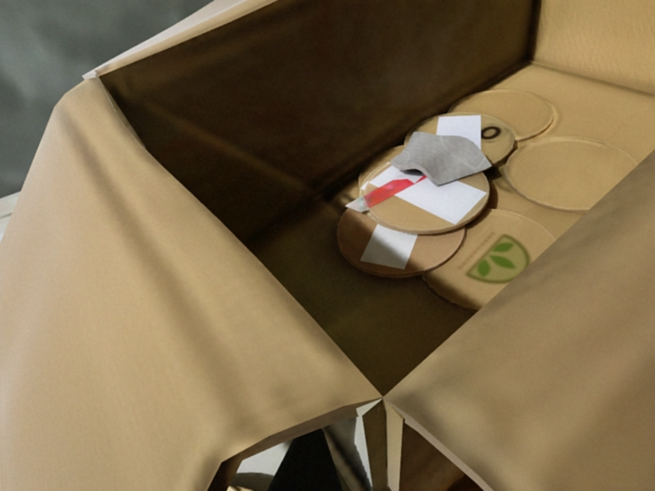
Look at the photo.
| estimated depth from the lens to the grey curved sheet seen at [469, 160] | 194 mm |
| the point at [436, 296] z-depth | 161 mm |
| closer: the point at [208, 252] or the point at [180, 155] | the point at [208, 252] |
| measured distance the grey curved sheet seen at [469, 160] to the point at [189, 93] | 123 mm |
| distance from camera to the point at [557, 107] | 234 mm |
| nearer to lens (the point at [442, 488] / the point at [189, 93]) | the point at [442, 488] |
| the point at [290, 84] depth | 175 mm |
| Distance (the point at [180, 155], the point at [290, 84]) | 54 mm |
